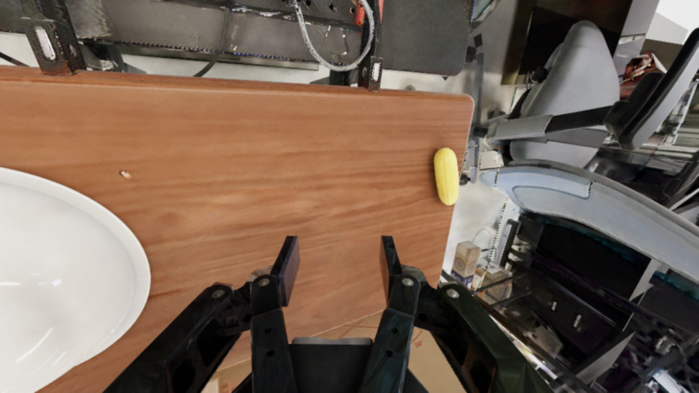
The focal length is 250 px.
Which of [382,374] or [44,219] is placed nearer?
[382,374]

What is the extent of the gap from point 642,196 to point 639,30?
955mm

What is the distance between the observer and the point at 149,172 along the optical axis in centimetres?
21.8

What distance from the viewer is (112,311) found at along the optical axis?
213 mm

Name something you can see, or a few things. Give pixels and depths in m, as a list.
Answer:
- grey cable [338,68]: 0.271 m
- swivel chair [565,122]: 0.654 m
- yellow corn cob [447,169]: 0.334 m

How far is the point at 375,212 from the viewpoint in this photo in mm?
340

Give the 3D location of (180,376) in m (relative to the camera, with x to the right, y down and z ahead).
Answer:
(-0.065, 0.070, 0.096)

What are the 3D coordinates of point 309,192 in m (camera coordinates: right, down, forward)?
(-0.046, -0.004, 0.289)

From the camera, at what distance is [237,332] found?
11.4cm

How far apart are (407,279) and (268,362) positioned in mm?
66

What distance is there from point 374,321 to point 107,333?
0.333 m

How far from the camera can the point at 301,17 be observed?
0.221m

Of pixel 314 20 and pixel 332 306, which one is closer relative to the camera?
pixel 314 20

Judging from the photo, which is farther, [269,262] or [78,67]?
[269,262]

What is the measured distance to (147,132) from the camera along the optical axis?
208mm

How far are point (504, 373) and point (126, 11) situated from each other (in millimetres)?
345

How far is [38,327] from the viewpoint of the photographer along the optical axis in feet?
0.549

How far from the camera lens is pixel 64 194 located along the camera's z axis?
19.7cm
